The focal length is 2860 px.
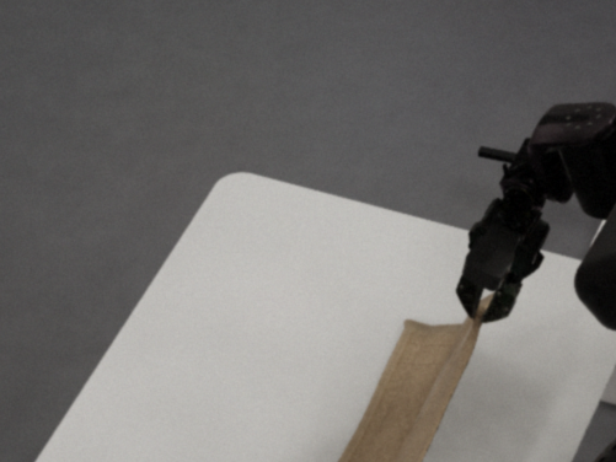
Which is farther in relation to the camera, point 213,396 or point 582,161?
point 213,396

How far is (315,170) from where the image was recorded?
5075 millimetres

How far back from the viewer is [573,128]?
3203 millimetres

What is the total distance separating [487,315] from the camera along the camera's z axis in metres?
3.465

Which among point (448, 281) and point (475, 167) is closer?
point (448, 281)

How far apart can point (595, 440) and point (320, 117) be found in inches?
36.55

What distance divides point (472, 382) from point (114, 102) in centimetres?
179.8

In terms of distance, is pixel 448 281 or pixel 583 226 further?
pixel 583 226

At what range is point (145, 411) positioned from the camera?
3535 mm

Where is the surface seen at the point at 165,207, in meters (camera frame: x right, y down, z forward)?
(-0.250, -0.042, 5.007)

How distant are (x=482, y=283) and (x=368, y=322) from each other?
408 millimetres

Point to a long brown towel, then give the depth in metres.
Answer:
(369,455), 3.465 metres

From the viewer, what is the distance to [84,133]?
5.160 metres

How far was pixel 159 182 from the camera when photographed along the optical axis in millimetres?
5056

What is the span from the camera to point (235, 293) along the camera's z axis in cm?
369.2

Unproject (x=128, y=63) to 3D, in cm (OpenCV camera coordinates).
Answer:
(-33.3, -31.2, 530.9)

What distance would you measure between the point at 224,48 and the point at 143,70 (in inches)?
6.37

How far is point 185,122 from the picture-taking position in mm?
5179
